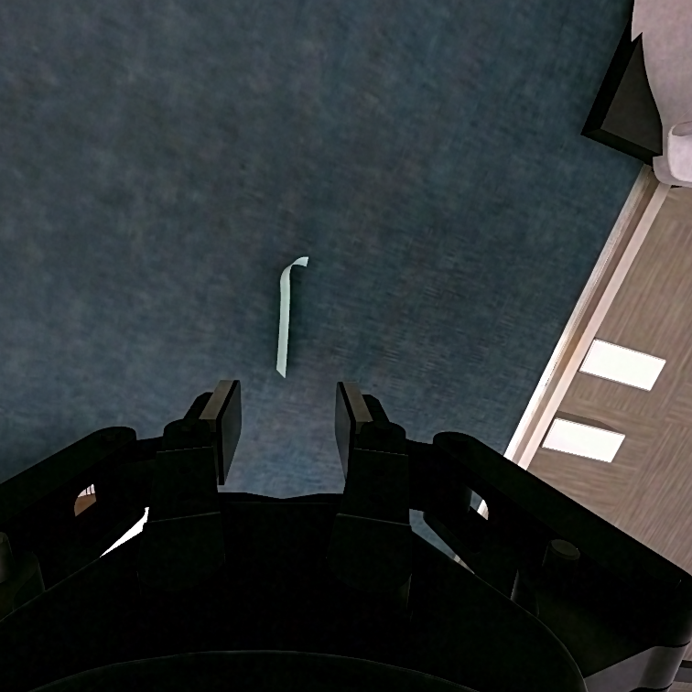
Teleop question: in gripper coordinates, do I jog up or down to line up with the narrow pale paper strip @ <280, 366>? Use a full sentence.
In the gripper's own frame, the vertical direction toward the narrow pale paper strip @ <280, 366> is down.
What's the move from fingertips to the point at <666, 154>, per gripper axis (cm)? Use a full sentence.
Using the gripper's own axes, the move from the fingertips to the point at <666, 154> is 21.6 centimetres to the right, 10.3 centimetres up and 13.0 centimetres forward.
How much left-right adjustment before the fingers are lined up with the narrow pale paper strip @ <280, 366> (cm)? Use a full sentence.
The left/right gap between the gripper fingers and the narrow pale paper strip @ <280, 366> measures 0.7 centimetres to the left.
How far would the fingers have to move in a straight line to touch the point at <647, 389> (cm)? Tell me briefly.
Distance from the fingertips to the point at <647, 389>: 35.9 centimetres.
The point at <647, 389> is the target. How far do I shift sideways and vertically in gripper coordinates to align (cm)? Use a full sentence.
To line the gripper up with the point at <647, 389> in its own frame, it should move 29.8 centimetres to the right and 6.6 centimetres down.
